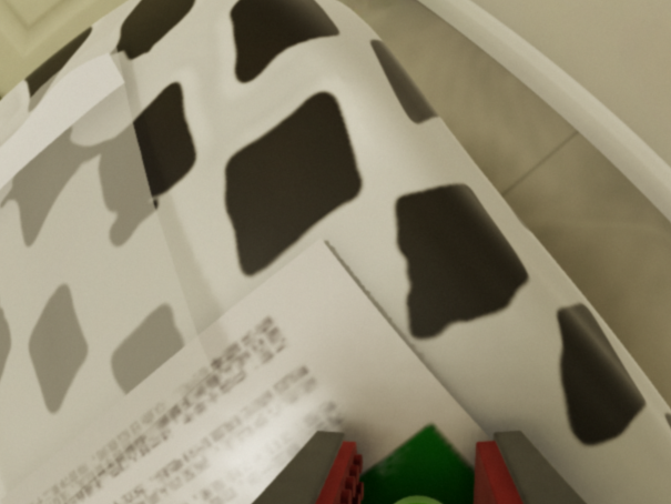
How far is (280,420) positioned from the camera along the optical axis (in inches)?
2.99

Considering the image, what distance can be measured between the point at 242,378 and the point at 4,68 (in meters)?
1.04

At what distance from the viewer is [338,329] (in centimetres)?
7.8

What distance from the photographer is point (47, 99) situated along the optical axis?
10.8 cm

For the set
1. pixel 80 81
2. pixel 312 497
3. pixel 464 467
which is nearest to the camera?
pixel 312 497

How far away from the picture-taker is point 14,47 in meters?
0.69

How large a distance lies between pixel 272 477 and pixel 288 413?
0.01 metres

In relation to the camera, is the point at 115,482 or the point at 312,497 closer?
the point at 312,497

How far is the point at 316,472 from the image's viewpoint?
52 millimetres

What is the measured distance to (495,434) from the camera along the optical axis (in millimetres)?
61

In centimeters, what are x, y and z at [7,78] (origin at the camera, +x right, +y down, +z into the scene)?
(-76.5, -34.7, 72.8)

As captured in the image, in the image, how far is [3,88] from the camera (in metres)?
0.74

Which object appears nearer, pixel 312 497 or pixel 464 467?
pixel 312 497

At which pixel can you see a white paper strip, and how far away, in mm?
(33, 131), 106 mm

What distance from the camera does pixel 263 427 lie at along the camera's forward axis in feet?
0.25

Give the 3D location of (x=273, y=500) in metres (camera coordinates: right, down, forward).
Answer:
(-0.008, 0.029, 0.044)

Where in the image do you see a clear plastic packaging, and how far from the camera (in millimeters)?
(105,325), 84 millimeters
